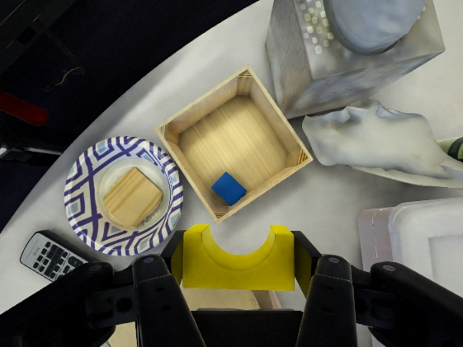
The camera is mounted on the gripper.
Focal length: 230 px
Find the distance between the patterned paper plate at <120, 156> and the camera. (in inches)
12.4 inches, roughly.
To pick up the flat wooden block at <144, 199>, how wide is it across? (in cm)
It's about 7.3 centimetres across.
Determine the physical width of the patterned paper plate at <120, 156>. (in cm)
Probably around 14.9 centimetres.
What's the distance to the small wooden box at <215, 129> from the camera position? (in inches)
Its depth is about 12.7 inches.
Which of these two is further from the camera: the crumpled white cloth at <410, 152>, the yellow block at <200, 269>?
The crumpled white cloth is the farther one.
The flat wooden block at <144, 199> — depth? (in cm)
I'd say 31.5 centimetres.
